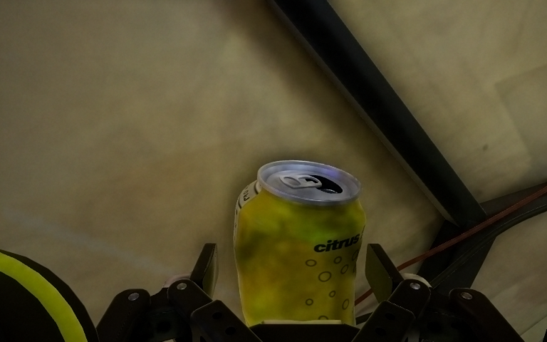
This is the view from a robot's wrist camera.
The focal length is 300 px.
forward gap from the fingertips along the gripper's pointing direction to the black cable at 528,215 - 2 inches.
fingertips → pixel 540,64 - 9 inches.
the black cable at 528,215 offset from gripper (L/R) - Right by 7 inches.
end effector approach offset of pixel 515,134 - 3 inches.
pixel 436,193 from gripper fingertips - 5 inches.
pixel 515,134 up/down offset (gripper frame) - Up by 2 inches.
